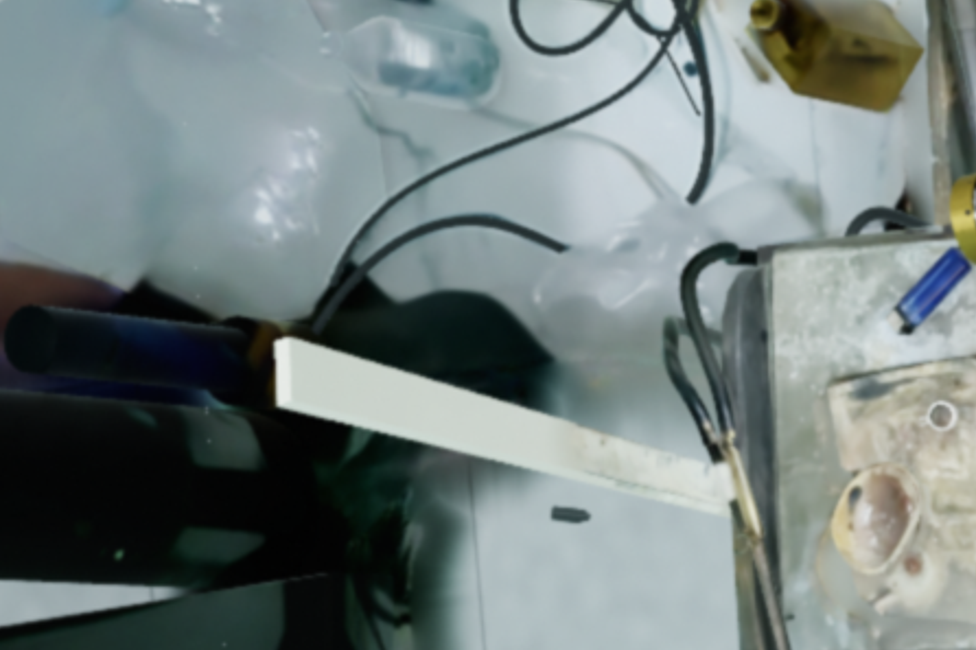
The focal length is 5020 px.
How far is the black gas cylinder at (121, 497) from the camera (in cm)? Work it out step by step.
Actual span: about 17.7 cm
Endpoints: (118, 584), (126, 400)
Span in pixels = sqrt((126 - 118)^2 + (584 - 400)^2) = 184 px
Depth = focal length * actual span / span in pixels = 5020 * 17.7 / 184 = 482.9 cm
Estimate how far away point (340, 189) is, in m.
5.04
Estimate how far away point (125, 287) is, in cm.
516.7
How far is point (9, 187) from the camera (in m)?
5.26
